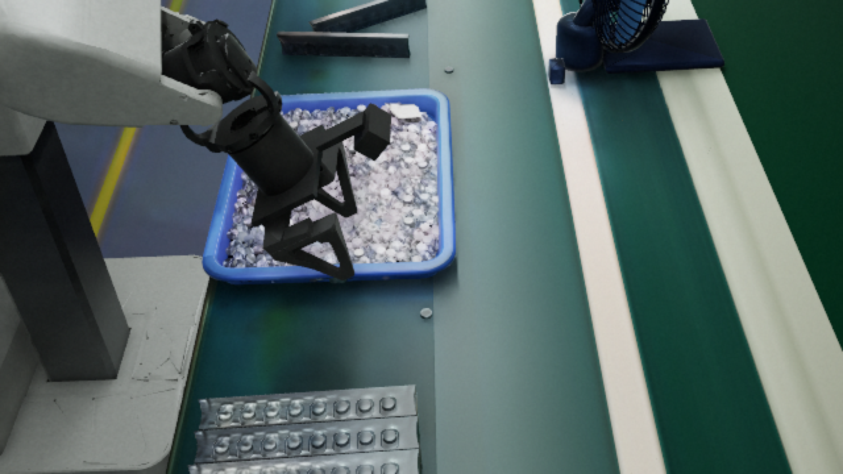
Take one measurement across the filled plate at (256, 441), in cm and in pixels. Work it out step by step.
Real size: about 18.3 cm
Opposite edges: (197, 444), (417, 435)
Size in pixels = sqrt((417 - 197)^2 + (444 - 435)^2) = 220 px
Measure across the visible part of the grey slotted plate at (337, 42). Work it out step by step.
Real size: about 18.5 cm
Opposite edges: (280, 43), (409, 46)
Size in pixels = sqrt((409 - 280)^2 + (46 - 43)^2) = 129 px
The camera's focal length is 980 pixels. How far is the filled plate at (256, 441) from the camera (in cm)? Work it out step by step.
Distance = focal length * real size / size in pixels = 980 * 18.3 / 220 = 81.5 cm
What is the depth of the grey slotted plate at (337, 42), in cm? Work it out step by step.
Distance = focal length * real size / size in pixels = 980 * 18.5 / 129 = 140.5 cm
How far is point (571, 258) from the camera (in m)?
1.063
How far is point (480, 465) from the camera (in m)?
0.871
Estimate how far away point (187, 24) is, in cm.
81.0
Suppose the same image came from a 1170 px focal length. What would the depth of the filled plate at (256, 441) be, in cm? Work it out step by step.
Distance = focal length * real size / size in pixels = 1170 * 18.3 / 220 = 97.3 cm
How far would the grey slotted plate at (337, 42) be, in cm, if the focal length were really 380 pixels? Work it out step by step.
Distance = focal length * real size / size in pixels = 380 * 18.5 / 129 = 54.5 cm
